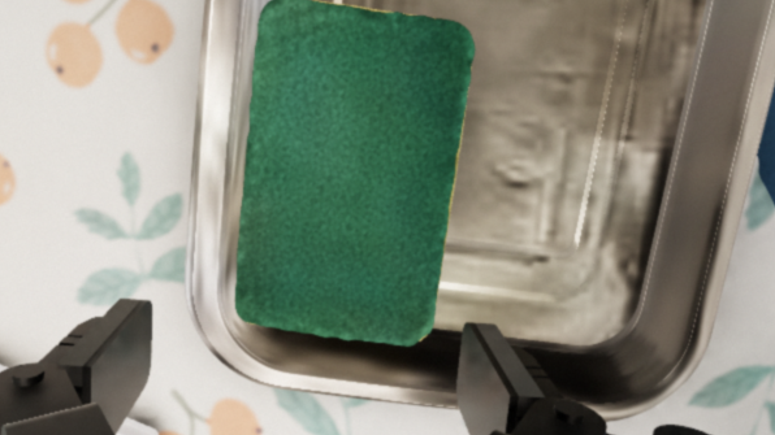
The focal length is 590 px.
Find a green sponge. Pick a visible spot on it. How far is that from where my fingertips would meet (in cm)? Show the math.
Where the fingertips would meet: pixel (306, 344), depth ~ 15.0 cm
Green sponge: pixel (342, 121), depth ~ 18.5 cm
Ahead = object depth - fingertip depth = 18.5 - 15.0 = 3.5 cm
Right of the fingertips ~ 1.0 cm
Down from the fingertips ~ -5.9 cm
Distance = sqrt(ahead**2 + right**2 + down**2) = sqrt(3.5**2 + 1.0**2 + (-5.9)**2) = 6.9 cm
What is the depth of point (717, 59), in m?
0.204
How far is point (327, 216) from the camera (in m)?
0.190
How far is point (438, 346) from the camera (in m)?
0.224
